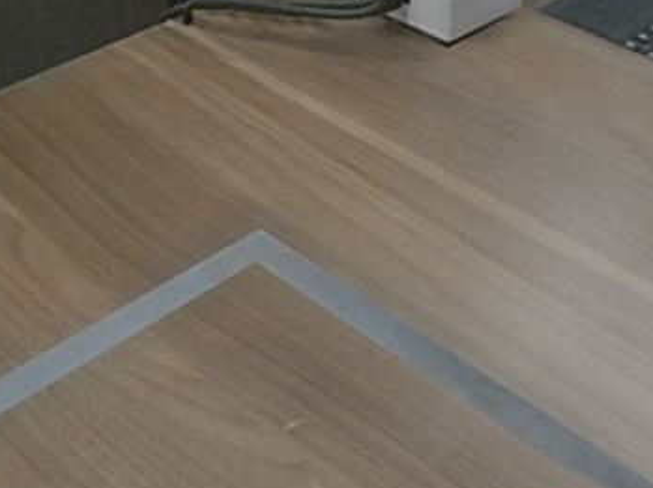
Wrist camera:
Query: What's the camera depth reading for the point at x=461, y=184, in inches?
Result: About 21.5 in.
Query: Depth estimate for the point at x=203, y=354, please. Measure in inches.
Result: About 18.3 in.
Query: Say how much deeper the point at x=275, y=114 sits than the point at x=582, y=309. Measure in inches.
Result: About 5.4 in.
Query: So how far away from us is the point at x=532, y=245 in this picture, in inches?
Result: About 19.9 in.
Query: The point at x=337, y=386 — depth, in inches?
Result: About 17.5 in.
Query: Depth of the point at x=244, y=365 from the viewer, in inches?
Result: About 18.0 in.
